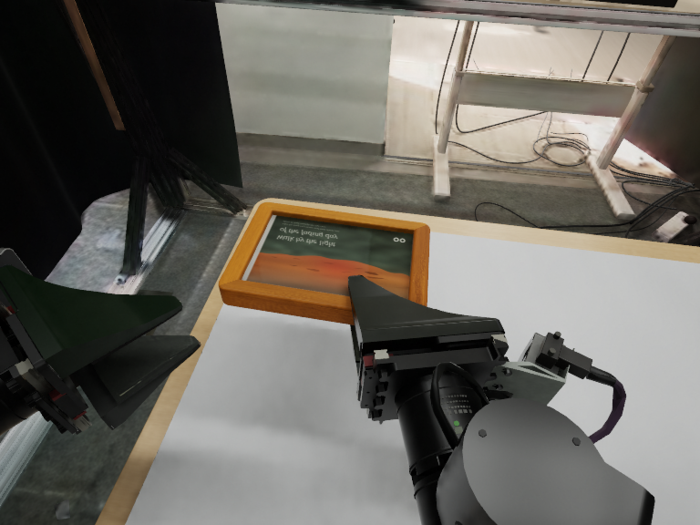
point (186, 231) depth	1.5 m
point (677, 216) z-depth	1.6 m
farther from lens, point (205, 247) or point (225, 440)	point (205, 247)
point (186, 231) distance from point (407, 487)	1.3 m
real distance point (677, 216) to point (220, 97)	1.8 m
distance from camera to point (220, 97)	1.4 m
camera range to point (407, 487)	0.4 m
